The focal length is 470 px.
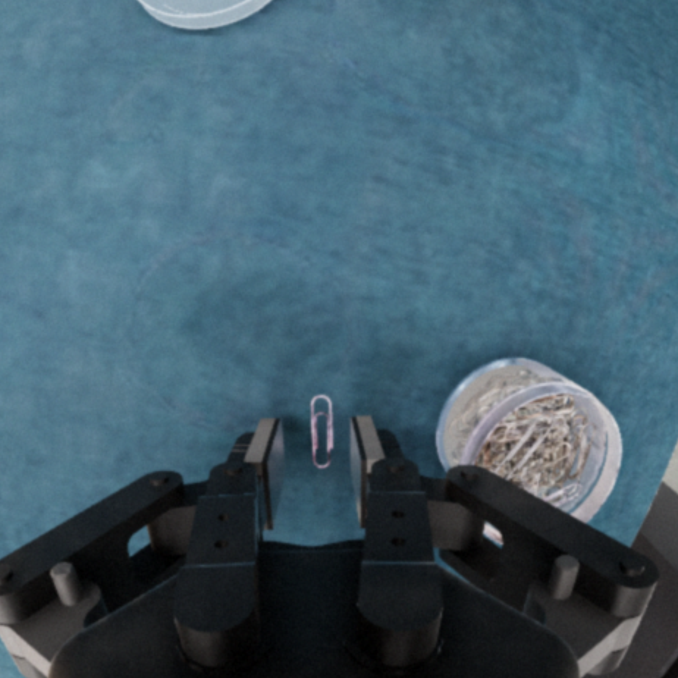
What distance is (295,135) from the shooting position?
14.9 centimetres

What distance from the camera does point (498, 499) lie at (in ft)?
0.319

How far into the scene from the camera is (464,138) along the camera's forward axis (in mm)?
151

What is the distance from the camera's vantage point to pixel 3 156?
143 millimetres

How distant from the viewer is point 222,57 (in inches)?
5.59

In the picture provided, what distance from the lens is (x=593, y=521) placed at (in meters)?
0.184

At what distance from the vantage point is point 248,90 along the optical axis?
0.145 metres

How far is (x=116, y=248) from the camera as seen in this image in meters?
0.154

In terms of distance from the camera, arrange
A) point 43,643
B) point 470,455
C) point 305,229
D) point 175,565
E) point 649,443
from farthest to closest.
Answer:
1. point 649,443
2. point 305,229
3. point 470,455
4. point 175,565
5. point 43,643

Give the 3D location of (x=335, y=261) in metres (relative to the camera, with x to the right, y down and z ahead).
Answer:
(-0.001, -0.026, 0.158)

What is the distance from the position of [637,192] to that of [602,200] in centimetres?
1.9

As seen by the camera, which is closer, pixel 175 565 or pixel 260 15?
pixel 175 565

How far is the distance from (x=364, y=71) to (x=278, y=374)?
0.112m

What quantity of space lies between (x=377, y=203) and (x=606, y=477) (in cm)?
12.3

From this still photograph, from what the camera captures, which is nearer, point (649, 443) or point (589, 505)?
point (589, 505)

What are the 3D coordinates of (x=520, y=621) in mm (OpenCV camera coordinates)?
(29, 44, 61)

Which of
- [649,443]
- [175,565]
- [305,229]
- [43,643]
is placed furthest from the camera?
[649,443]

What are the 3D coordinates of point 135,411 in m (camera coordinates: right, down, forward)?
(-0.077, 0.027, 0.166)

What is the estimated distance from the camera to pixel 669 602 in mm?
243

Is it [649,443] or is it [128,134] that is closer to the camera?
[128,134]

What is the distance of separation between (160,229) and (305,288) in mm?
55

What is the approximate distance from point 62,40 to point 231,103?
7.8cm

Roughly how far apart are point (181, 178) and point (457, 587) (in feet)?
0.480
